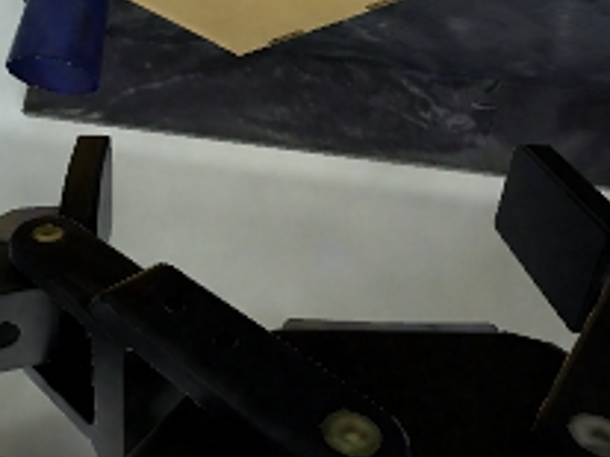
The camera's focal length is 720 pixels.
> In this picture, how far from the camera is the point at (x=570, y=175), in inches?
6.0 in.
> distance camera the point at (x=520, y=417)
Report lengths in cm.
9.1 cm.
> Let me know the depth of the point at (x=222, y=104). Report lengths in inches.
29.7 in.
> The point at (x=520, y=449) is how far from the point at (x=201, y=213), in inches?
26.6 in.
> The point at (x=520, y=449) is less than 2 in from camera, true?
No.
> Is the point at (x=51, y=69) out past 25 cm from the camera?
Yes.
